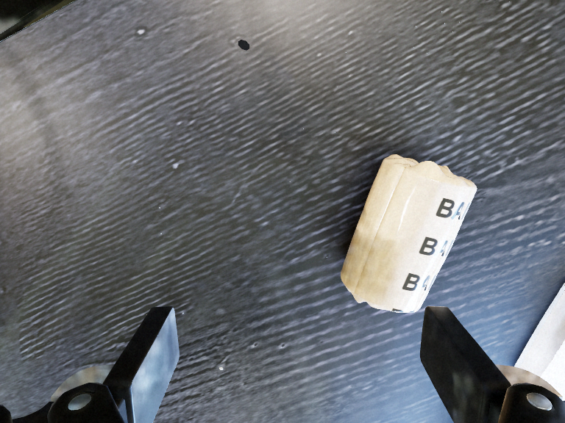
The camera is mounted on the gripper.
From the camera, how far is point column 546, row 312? The depth is 242 mm.
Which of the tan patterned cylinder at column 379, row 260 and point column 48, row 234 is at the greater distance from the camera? point column 48, row 234
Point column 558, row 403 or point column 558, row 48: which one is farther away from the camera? My answer is point column 558, row 48.
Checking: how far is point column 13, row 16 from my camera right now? Around 741 mm.
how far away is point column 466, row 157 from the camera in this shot I'd say 214 mm.
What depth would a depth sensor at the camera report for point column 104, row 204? I'd estimate 216 mm.
